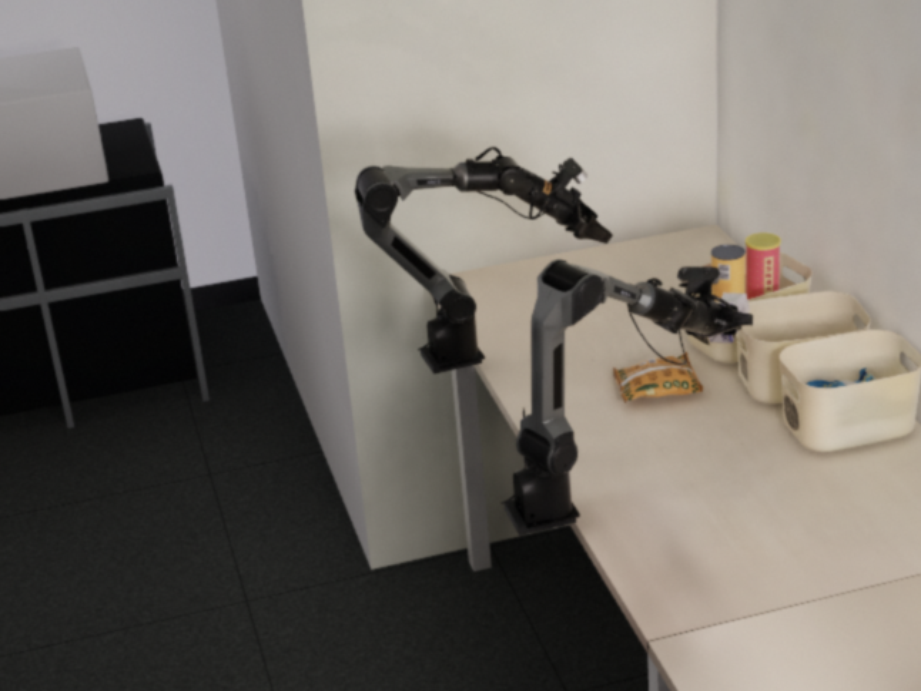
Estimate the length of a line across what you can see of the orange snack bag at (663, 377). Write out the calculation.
Real size ≈ 15.4 cm
Edges: (617, 386), (695, 371)
Size in the image = sqrt((695 - 617)^2 + (386 - 371)^2) = 79 px
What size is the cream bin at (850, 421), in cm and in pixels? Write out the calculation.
Real size ≈ 25.1 cm
Edges: (783, 402), (920, 377)
Size in the image = sqrt((920 - 783)^2 + (402 - 377)^2) = 139 px
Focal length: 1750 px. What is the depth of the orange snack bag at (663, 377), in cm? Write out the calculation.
Depth = focal length * real size / size in the image = 1750 * 15.4 / 79 = 341.1 cm
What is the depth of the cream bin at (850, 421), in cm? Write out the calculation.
Depth = focal length * real size / size in the image = 1750 * 25.1 / 139 = 316.0 cm
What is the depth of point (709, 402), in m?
3.34
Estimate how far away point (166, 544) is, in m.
4.35
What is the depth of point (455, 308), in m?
3.37
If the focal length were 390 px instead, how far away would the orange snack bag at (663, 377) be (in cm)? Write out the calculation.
Depth = focal length * real size / size in the image = 390 * 15.4 / 79 = 76.0 cm
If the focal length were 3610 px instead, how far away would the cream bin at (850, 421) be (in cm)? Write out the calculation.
Depth = focal length * real size / size in the image = 3610 * 25.1 / 139 = 651.9 cm
